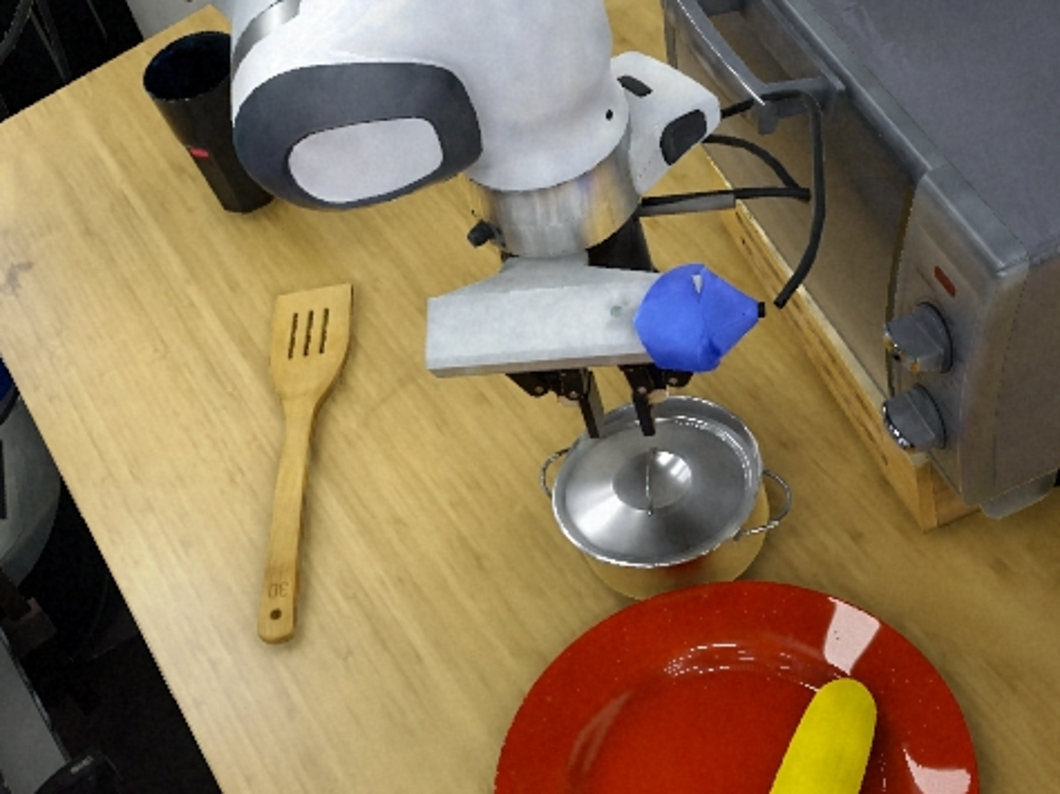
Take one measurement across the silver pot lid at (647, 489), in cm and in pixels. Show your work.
True size ~ 11.9 cm
Endpoints: (552, 489), (755, 489)
Size in the image = 755 - 552 = 203 px
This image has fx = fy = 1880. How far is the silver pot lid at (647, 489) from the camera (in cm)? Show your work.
Depth = focal length * true size / size in the image = 1880 * 11.9 / 203 = 110.2 cm
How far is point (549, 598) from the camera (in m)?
1.143
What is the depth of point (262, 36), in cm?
85.2
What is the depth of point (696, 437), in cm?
112.0
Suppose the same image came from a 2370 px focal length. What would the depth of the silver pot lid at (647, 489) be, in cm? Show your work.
Depth = focal length * true size / size in the image = 2370 * 11.9 / 203 = 138.9 cm
